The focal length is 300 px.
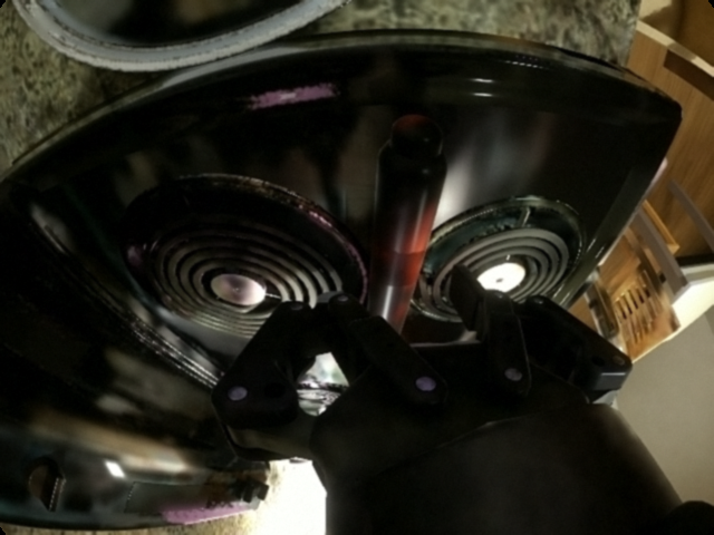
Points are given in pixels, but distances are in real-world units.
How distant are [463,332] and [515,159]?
244mm

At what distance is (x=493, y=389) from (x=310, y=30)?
20.0 cm

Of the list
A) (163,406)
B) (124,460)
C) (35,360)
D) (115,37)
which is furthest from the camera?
(163,406)

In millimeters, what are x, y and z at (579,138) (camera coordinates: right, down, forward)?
(138, -80, 142)

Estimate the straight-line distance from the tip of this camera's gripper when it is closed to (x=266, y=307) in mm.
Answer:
206

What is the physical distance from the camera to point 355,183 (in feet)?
0.578

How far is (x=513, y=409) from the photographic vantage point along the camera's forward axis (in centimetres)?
6.7

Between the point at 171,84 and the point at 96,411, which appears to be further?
the point at 96,411

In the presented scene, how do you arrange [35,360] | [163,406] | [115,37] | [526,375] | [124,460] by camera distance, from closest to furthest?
[526,375] < [115,37] < [35,360] < [124,460] < [163,406]

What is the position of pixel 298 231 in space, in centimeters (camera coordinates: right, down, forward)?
(-4.6, -2.8, 23.4)

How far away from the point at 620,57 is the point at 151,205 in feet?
1.225

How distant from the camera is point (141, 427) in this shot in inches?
11.19

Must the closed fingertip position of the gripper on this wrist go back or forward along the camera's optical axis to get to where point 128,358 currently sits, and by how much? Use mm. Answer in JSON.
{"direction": "forward", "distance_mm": 121}

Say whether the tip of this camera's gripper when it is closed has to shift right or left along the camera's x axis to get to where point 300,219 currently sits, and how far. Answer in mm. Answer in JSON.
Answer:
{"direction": "left", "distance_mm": 66}

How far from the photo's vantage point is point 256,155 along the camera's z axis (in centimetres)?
15.7

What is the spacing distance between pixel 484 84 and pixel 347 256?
0.523 feet

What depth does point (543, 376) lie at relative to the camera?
78 millimetres

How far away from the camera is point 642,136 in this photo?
13.0 cm

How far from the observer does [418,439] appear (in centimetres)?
6.2

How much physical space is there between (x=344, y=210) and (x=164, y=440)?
0.400 meters

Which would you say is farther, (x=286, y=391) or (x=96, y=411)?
(x=96, y=411)

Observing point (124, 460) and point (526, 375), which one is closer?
point (526, 375)

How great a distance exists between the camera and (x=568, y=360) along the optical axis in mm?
105

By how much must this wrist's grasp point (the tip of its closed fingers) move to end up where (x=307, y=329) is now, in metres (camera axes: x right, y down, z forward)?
(-0.046, 0.018, -0.058)

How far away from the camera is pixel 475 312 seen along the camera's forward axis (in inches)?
5.28

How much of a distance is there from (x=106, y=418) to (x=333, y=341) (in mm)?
323

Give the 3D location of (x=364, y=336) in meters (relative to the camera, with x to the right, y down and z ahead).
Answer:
(0.002, 0.021, 0.091)
